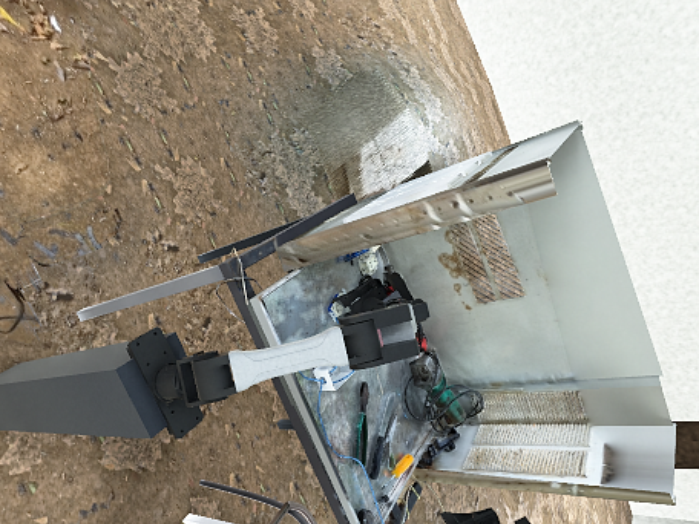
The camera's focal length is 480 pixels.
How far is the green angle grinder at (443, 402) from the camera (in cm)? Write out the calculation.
Physical size ≈ 24.1 cm
Endpoints: (410, 370), (464, 422)
Size in the image = √((464 - 410)² + (422 - 370)²) = 75 px
Distance from the camera = focal length × physical size / size in the image = 480 × 24.1 / 75 = 154.2 cm
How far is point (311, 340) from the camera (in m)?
0.81
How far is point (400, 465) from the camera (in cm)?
136.9
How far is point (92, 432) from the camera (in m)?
0.98
